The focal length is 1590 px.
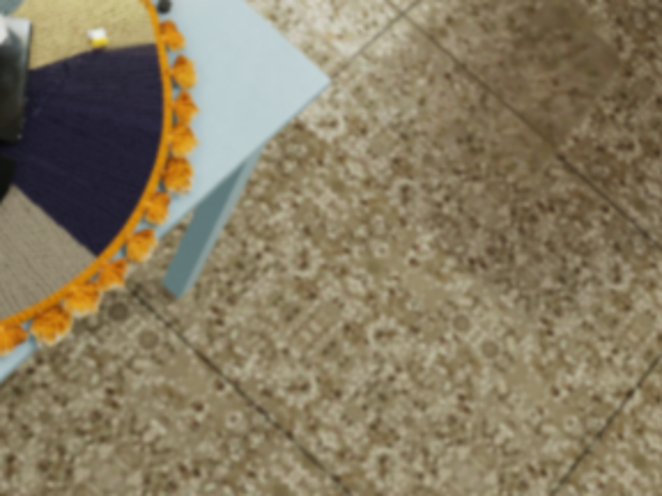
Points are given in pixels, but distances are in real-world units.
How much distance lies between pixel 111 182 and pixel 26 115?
0.117 meters

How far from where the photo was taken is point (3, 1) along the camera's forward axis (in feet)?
5.847

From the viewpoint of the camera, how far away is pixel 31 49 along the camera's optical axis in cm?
176.7

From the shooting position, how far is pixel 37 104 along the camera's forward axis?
1742 mm

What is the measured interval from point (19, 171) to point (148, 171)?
136 mm

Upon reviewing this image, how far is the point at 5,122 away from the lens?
1.711 m

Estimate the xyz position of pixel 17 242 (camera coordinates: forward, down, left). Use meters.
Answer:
(1.672, -0.007, 0.325)

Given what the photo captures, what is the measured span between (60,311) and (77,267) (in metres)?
0.053

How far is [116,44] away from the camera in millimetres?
1798

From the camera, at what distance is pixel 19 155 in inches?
67.41

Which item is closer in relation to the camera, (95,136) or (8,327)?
(8,327)

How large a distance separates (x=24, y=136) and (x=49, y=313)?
20.5cm

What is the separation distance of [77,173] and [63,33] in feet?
0.570

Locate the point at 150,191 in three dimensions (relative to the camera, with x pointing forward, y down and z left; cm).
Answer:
(173.6, -6.1, 19.5)

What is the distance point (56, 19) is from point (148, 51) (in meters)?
0.107

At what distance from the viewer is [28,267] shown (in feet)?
5.460

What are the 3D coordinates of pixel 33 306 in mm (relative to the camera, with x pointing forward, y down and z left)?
(1648, 59, 303)

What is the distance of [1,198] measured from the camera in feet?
5.516

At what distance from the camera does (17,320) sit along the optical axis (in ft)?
5.378

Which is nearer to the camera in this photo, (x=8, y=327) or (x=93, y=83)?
(x=8, y=327)
